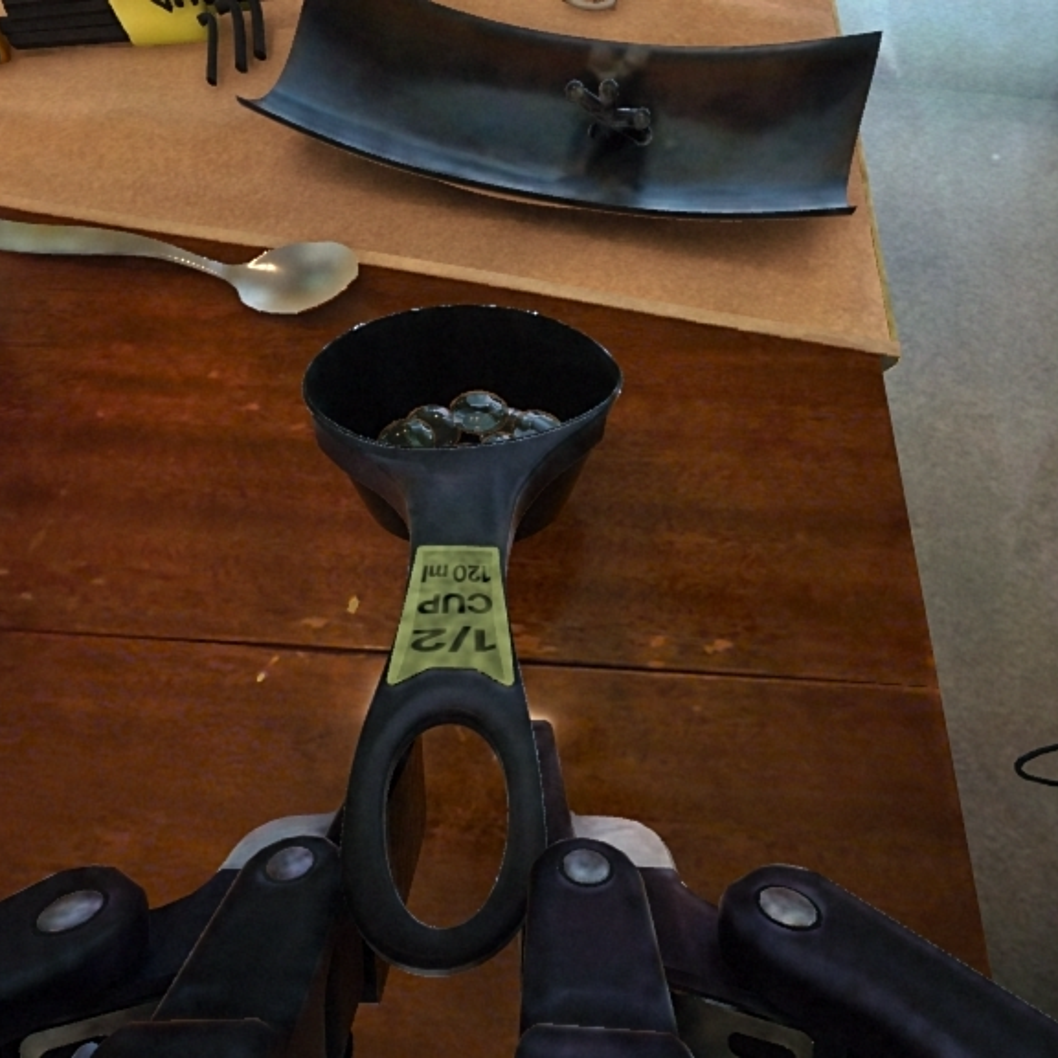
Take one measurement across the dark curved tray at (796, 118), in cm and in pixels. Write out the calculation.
Physical size: about 26.0 cm
Opposite edges: (270, 90), (859, 131)
Size in the image = sqrt((859 - 270)^2 + (131 - 90)^2) = 590 px
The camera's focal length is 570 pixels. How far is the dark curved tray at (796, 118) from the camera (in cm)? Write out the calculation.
Depth = focal length * physical size / size in the image = 570 * 26.0 / 590 = 25.1 cm
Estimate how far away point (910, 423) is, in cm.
106.8
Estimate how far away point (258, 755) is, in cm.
19.3
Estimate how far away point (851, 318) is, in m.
0.24
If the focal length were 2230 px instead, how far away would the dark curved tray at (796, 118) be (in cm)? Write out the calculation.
Depth = focal length * physical size / size in the image = 2230 * 26.0 / 590 = 98.3 cm
